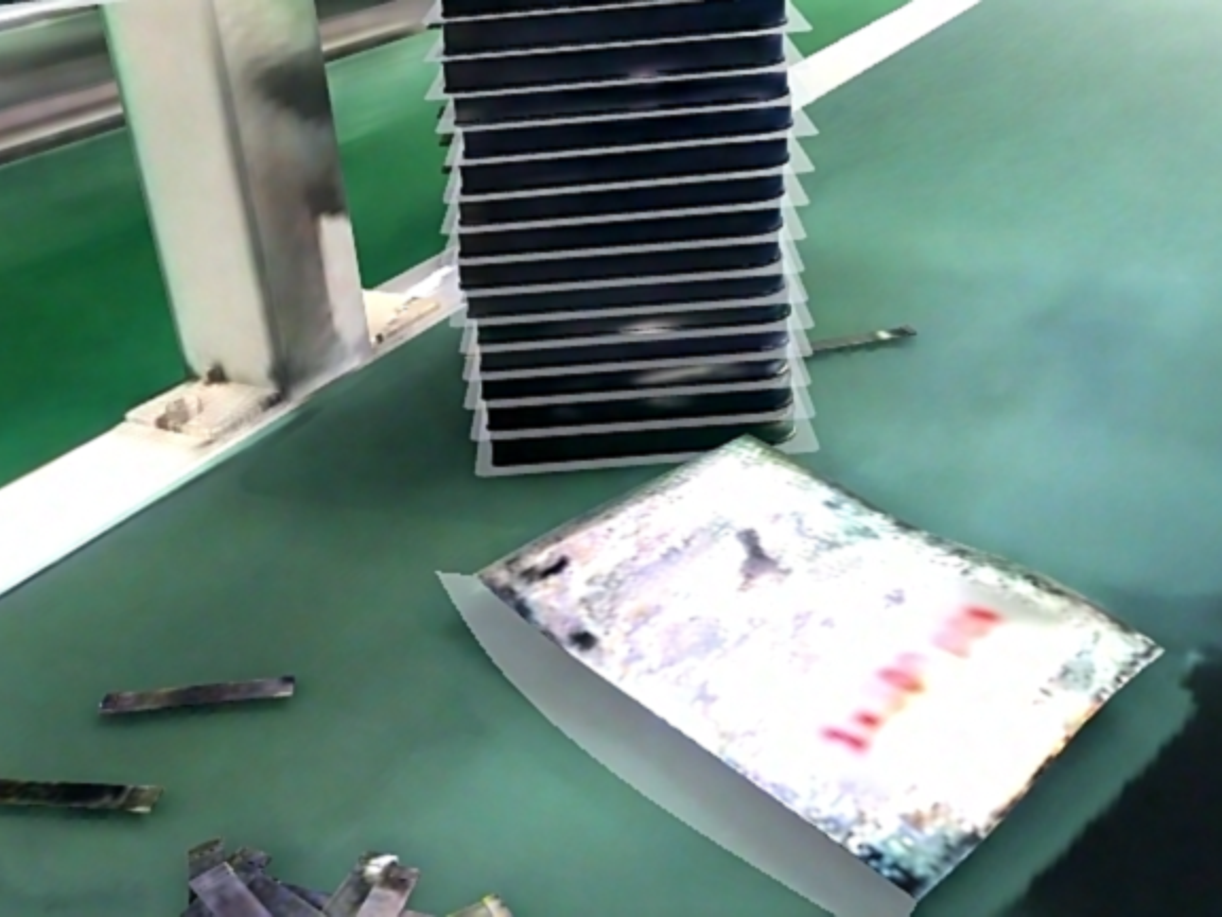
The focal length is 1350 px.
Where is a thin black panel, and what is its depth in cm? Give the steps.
Pixel: (637, 406)
Opposite edges: (473, 425), (812, 401)
Size in the image = sqrt((812 - 473)^2 + (425 - 401)^2) = 340 px
Physical size: about 10.1 cm
Depth = focal length * physical size / size in the image = 1350 * 10.1 / 340 = 40.1 cm
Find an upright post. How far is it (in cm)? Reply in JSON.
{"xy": [266, 304], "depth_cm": 44.1}
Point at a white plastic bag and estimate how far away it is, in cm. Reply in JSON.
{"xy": [940, 712], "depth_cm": 26.0}
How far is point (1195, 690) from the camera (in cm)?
27.8
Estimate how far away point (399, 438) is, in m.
0.424
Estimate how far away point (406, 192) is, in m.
0.707
